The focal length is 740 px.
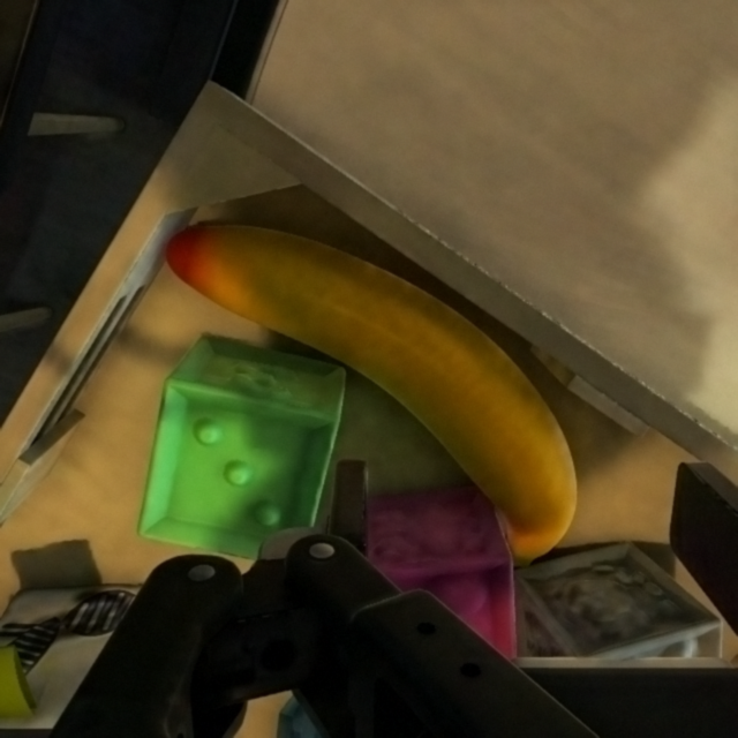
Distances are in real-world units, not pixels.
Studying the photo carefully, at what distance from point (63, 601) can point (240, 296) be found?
147 millimetres

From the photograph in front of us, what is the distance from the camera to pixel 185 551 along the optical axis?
29.3 centimetres

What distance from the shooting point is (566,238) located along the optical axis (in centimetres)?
26.8

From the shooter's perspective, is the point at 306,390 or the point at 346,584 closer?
the point at 346,584

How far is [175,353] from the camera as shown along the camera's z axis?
27.1 centimetres

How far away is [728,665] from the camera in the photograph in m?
0.097

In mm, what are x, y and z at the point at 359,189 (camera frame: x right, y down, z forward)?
(-3, -51, 209)

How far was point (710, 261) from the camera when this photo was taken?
271 mm

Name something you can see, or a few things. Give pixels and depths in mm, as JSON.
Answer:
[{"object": "green block", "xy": [261, 416], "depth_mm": 225}, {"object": "banana", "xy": [305, 284], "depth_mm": 230}]

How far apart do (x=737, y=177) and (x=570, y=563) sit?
0.510 ft

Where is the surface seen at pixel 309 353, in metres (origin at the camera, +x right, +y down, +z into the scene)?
(-0.022, -0.006, 0.272)

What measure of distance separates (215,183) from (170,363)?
87 mm

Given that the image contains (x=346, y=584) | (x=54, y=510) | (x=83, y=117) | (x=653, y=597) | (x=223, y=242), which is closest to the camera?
(x=346, y=584)

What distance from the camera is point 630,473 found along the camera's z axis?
0.942ft

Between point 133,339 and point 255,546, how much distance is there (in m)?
0.091

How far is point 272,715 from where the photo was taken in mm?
314

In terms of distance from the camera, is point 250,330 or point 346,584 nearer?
point 346,584

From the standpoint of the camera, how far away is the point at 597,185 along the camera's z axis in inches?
10.37
